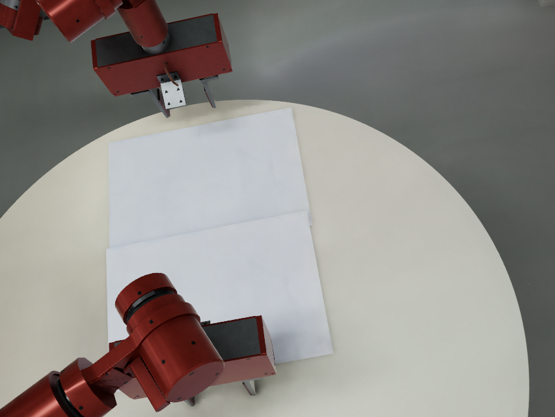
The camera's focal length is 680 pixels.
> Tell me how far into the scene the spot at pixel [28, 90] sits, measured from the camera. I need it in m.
2.06
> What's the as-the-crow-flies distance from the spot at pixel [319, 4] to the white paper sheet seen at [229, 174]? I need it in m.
1.23
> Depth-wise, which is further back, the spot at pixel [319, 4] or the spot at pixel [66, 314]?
spot at pixel [319, 4]
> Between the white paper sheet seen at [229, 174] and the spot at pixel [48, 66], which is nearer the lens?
white paper sheet seen at [229, 174]
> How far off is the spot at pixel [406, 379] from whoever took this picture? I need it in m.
0.82
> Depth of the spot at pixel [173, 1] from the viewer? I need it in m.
2.16
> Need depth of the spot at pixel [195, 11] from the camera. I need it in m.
2.12
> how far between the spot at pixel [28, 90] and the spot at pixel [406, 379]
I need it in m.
1.64
